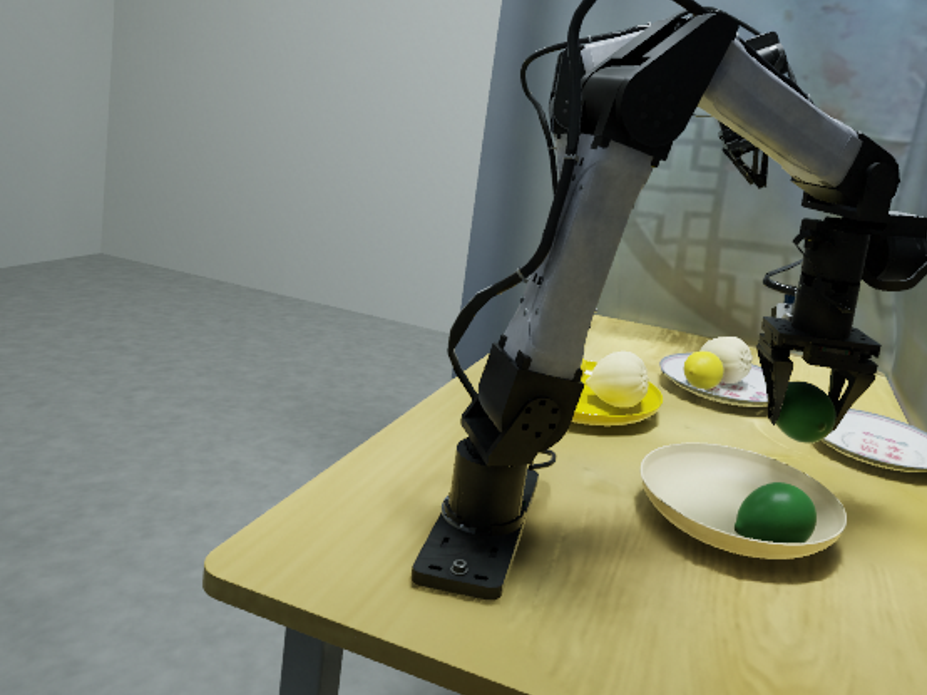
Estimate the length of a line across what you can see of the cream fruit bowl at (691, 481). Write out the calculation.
True size ≈ 19.0 cm
Opposite edges: (641, 468), (839, 534)
Size in the image = √((839 − 641)² + (534 − 468)²) = 209 px
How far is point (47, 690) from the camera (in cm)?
131.4
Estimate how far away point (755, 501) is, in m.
0.663
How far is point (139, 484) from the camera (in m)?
1.990
